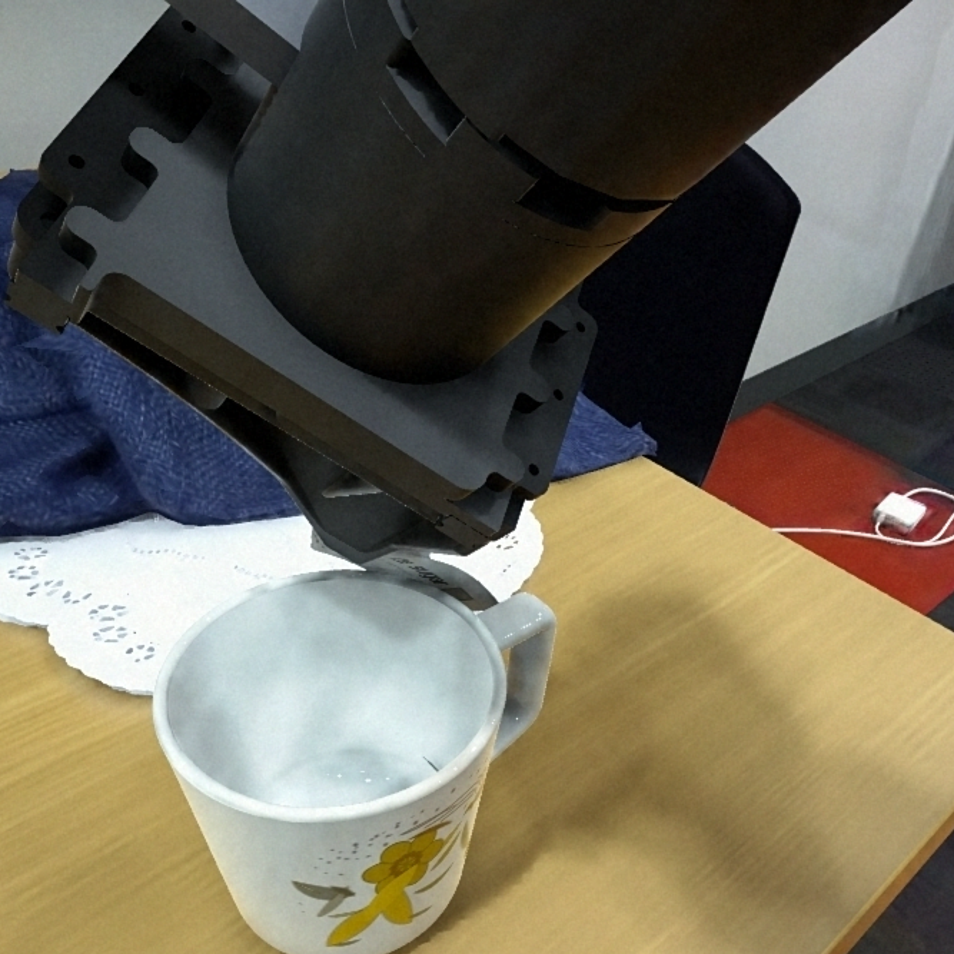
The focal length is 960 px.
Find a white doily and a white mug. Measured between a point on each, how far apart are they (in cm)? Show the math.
White doily: at (195, 591), depth ≈ 42.0 cm
White mug: at (333, 794), depth ≈ 33.5 cm
Offset across the image ≈ 10.4 cm
Depth offset = 42.0 − 33.5 = 8.5 cm
Total distance = √(offset across the image² + depth offset²) = √(10.4² + 8.5²) = 13.4 cm
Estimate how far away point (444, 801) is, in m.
0.248
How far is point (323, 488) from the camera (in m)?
0.233
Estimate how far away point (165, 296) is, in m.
0.146
